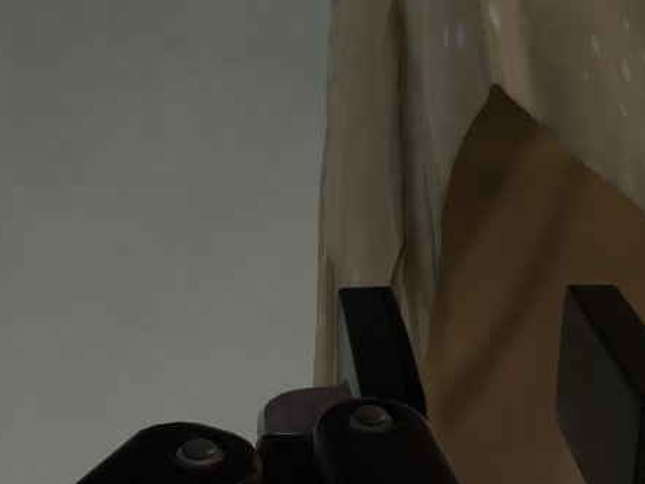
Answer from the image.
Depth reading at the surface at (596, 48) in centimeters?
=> Roughly 17.5 cm.
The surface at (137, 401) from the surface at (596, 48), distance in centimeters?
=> Roughly 47.3 cm.
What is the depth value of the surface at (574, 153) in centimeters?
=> Roughly 15.9 cm.
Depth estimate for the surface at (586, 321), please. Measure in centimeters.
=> Roughly 15.8 cm.
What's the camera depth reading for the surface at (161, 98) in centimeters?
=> Roughly 70.3 cm.
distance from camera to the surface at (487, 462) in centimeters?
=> Roughly 40.4 cm.
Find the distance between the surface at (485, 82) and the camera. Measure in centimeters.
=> Roughly 13.9 cm.
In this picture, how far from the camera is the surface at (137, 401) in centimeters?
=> Roughly 61.5 cm.
